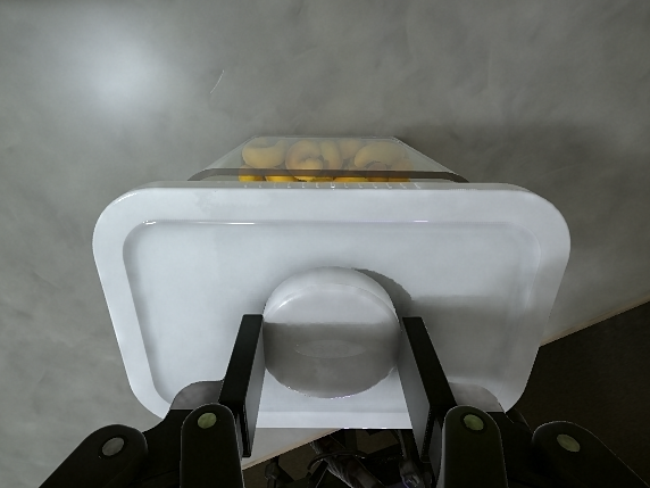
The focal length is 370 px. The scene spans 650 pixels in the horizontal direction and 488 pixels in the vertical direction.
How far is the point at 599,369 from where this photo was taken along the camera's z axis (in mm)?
1439

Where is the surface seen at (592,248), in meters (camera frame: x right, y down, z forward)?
(0.264, 0.005, 0.369)

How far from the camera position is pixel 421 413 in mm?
100

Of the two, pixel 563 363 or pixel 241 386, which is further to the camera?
pixel 563 363

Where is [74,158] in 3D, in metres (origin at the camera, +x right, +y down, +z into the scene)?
(-0.225, -0.076, 0.323)

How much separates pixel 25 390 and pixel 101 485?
0.51 m

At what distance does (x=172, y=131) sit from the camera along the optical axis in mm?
315

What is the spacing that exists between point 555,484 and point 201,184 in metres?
0.12

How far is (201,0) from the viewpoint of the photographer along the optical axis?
27.6cm

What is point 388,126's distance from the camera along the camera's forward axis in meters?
0.32

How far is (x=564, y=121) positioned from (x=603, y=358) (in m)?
1.50

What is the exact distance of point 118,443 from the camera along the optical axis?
76 mm

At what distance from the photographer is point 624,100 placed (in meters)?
0.31

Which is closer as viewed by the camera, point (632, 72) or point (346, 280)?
point (346, 280)

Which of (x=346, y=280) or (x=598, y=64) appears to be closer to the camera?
(x=346, y=280)

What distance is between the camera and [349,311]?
11.8cm

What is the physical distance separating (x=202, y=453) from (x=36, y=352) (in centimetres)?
46.8

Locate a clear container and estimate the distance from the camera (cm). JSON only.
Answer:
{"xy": [283, 149], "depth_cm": 23.6}
